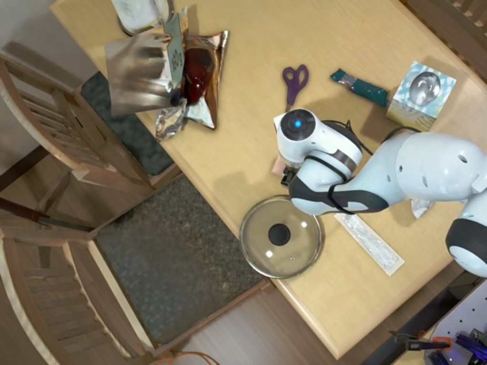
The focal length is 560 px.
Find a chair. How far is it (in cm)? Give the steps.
Position in the image: (160, 287)
Endpoints: (117, 214), (162, 363)
Apparent span = √((162 − 117)² + (363 − 214)²) = 156 px
Real span ≈ 49.2 cm
Depth = focal length × real span / apparent span = 560 × 49.2 / 156 = 176.6 cm
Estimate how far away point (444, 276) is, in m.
2.111
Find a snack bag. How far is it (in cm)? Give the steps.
Position in the image: (157, 64)
Endpoints: (106, 65), (184, 57)
Apparent span = √((184 − 106)² + (65 − 57)²) = 78 px
Real span ≈ 21.6 cm
Depth = focal length × real span / apparent span = 560 × 21.6 / 78 = 155.1 cm
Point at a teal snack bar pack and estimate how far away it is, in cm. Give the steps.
Position in the image: (355, 82)
Endpoints: (332, 73), (389, 100)
Apparent span = √((389 − 332)² + (100 − 73)²) = 63 px
Real span ≈ 16.6 cm
Depth = focal length × real span / apparent span = 560 × 16.6 / 63 = 147.6 cm
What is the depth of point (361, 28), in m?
1.534
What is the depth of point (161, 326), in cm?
171.0
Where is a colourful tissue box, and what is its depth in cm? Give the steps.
Position in the image: (412, 104)
Endpoints: (399, 86), (441, 109)
Apparent span = √((441 − 399)² + (109 − 86)²) = 48 px
Real span ≈ 11.2 cm
Depth = focal length × real span / apparent span = 560 × 11.2 / 48 = 130.7 cm
